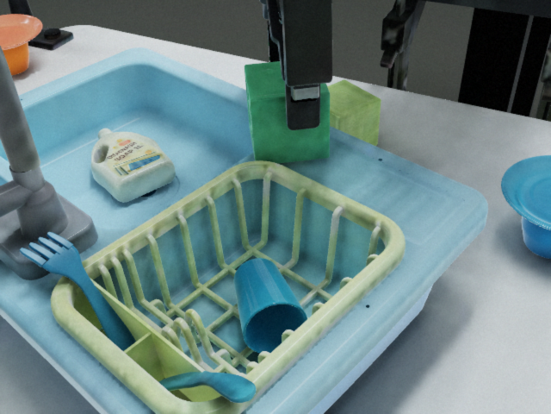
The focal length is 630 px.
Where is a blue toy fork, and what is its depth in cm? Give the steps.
Location: (65, 266)
Edge pixels: (37, 240), (128, 327)
Size in pixels = √((128 - 37)² + (327 - 240)²) = 126 px
Actual size ≈ 7.3 cm
Depth = focal length × actual size / size in pixels = 630 × 7.3 / 126 = 36.5 cm
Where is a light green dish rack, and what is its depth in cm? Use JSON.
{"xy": [136, 369], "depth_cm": 31.4}
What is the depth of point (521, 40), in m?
0.829
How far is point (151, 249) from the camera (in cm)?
40.0
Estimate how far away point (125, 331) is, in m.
0.362
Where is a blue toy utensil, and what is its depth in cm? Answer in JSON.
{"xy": [225, 381], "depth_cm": 29.1}
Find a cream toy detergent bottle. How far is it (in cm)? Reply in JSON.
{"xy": [135, 172], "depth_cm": 51.9}
